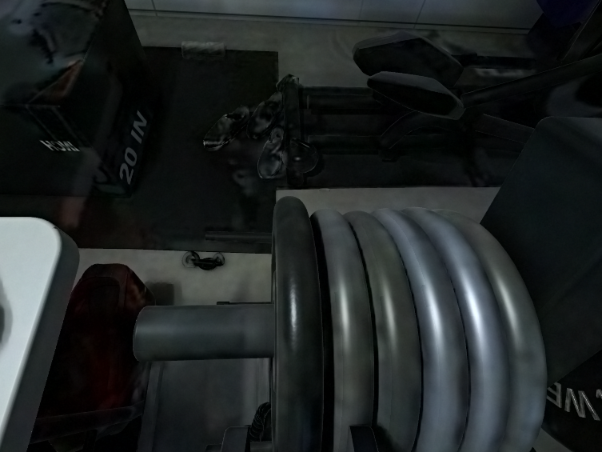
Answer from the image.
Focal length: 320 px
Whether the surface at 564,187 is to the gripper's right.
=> Yes.
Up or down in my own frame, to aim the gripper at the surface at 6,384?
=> In the tool frame, the vertical direction toward the surface at 6,384 is down.
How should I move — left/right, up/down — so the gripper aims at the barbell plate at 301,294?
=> Translate 0 inches to the right and 2 inches up.
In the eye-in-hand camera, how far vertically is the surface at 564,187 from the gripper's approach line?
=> Approximately 3 inches up.
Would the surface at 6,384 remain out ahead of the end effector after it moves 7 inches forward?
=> No.
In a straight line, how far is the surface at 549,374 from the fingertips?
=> Around 5 inches, I'd say.
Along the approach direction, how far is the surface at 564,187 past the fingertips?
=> Approx. 1 inch.
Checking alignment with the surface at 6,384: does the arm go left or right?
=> Left!
